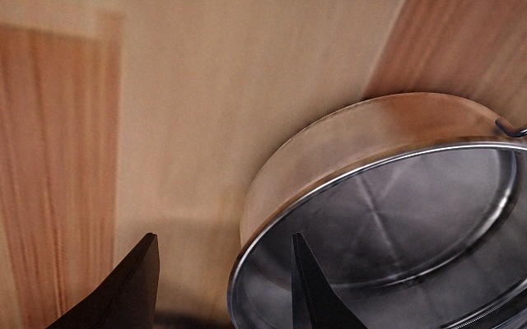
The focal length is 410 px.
Measured left/right from the fingertips, the point at (469, 262) sits 85 mm to the right.
Seen from the wrist camera, the point at (512, 111) sits off the gripper axis vertically, at 39 mm up.
Measured from the fingertips, the point at (235, 197) is 16 mm away.
The remaining forward travel before the fingers are even with the point at (512, 111) is 10 mm.
